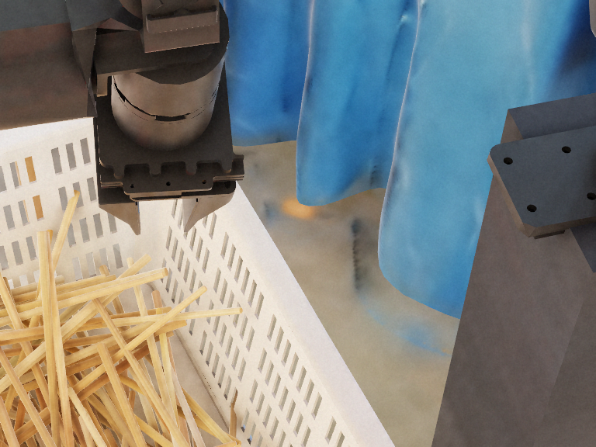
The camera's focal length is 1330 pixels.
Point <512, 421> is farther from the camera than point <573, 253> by 17.3 centimetres.
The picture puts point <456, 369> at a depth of 110.6 centimetres.
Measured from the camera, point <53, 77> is 63.2 centimetres away.
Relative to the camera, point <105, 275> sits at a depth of 111.7 centimetres.
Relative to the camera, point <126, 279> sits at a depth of 101.3 centimetres.
